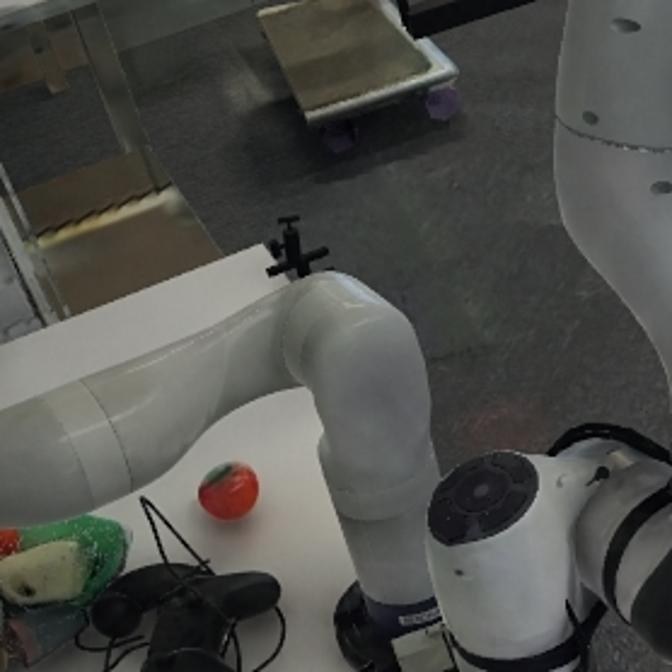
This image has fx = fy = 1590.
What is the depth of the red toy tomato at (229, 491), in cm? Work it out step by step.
True span: about 5.8 cm
Edge pixels: (198, 491), (258, 491)
Span in pixels = 258 - 198 = 60 px
Depth = focal length * true span / span in pixels = 1590 * 5.8 / 60 = 153.7 cm
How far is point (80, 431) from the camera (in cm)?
110.8
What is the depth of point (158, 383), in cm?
114.5
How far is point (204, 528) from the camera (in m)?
1.582
